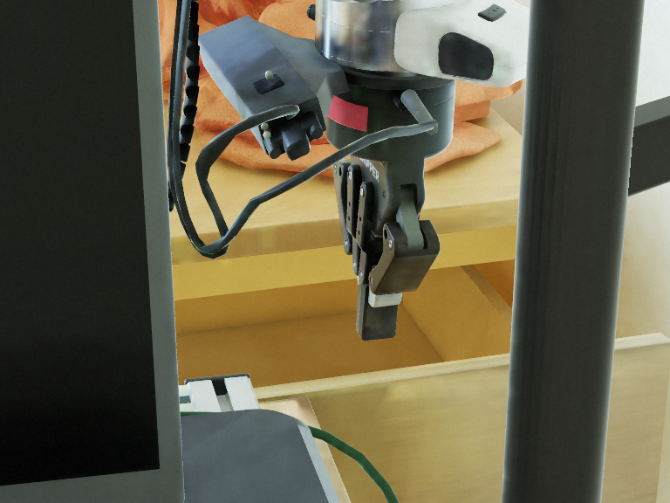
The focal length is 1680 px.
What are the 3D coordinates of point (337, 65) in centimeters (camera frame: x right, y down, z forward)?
(0.1, -10.2, 92.0)

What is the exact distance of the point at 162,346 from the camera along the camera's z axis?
538 mm

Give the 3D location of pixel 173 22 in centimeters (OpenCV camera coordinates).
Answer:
(-13.4, -18.9, 138.4)

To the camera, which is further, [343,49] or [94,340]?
[343,49]

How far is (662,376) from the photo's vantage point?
1.139 metres

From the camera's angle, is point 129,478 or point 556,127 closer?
point 556,127

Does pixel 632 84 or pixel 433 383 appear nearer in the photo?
pixel 632 84

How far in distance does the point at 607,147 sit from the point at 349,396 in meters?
0.611

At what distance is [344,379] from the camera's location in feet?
3.547

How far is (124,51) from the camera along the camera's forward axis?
1.668 ft

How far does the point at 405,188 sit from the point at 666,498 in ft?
1.557

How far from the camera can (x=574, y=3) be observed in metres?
0.461

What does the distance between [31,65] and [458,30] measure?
0.417 meters

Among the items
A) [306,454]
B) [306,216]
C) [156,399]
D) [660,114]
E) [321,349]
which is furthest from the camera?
[321,349]

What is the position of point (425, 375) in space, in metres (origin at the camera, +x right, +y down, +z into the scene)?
(0.058, 0.080, 1.084)

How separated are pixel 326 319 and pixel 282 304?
0.044 metres

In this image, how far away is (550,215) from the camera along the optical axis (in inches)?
19.25

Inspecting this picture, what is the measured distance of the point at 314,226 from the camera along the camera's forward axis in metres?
1.197

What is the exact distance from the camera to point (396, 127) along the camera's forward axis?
33.05 inches

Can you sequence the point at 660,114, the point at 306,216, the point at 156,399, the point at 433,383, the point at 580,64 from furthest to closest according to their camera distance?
the point at 306,216 → the point at 433,383 → the point at 156,399 → the point at 660,114 → the point at 580,64

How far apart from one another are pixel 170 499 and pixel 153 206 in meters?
0.100

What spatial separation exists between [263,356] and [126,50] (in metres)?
0.973

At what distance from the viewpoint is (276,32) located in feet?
3.131
